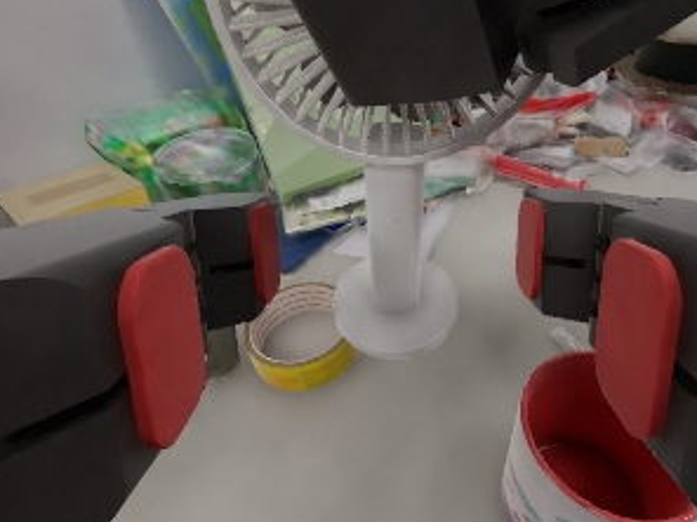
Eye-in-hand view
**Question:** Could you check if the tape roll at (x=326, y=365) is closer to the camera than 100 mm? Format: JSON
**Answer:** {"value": false}

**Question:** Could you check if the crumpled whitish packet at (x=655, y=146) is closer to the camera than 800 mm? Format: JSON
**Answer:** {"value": true}

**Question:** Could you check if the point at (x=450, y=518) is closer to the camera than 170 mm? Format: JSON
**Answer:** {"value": false}

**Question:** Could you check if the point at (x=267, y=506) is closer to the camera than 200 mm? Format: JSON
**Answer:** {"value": false}

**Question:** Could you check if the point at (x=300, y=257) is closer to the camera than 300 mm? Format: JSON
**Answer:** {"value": false}

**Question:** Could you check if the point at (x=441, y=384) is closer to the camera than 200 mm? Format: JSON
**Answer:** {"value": false}

